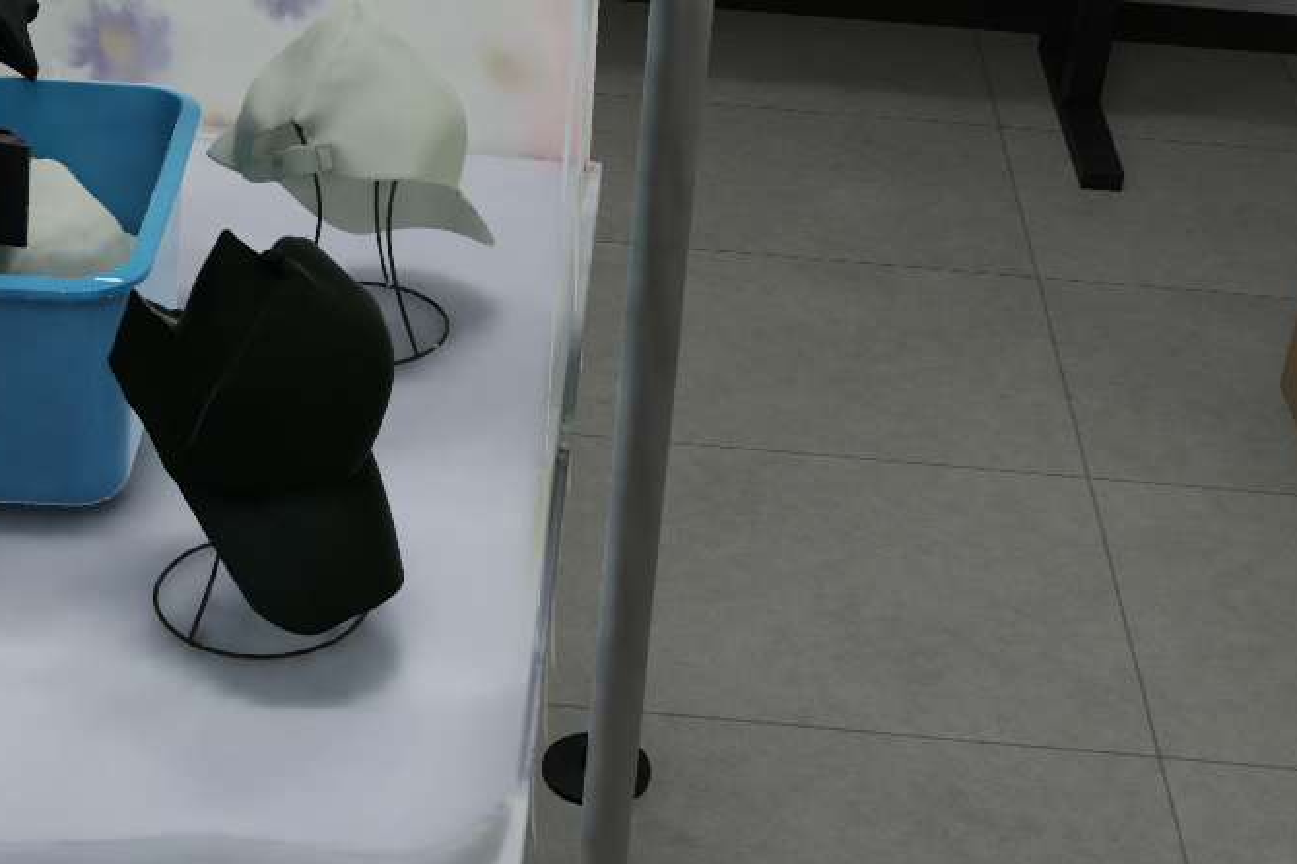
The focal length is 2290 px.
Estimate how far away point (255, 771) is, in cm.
131.7
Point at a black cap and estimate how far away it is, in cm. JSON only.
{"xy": [292, 375], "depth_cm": 131.5}
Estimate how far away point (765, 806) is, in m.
2.465
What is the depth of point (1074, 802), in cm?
250.2
